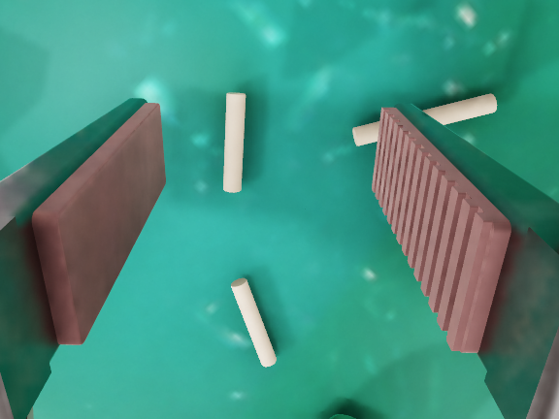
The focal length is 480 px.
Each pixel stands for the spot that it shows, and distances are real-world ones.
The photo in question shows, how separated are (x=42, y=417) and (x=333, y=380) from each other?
10.1cm

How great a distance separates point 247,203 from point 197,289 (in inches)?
1.28

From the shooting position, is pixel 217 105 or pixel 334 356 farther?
pixel 334 356

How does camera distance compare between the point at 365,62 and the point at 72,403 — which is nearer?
the point at 365,62

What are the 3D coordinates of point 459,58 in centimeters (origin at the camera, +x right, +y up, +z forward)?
(4.8, 4.1, 13.0)

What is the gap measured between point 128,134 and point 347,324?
100 millimetres

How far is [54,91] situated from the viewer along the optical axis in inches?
5.05

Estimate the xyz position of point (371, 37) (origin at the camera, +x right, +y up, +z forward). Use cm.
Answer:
(2.4, 4.6, 12.8)

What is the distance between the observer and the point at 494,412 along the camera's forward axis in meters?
0.17

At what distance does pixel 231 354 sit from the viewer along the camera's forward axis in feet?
0.51

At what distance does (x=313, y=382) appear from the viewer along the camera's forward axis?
16.1 cm

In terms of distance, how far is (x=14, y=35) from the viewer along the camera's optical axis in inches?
4.86

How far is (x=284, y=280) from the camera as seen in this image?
14.9 cm

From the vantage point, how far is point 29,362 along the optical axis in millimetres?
53

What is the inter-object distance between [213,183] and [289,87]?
35 mm

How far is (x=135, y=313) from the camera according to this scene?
0.15 meters
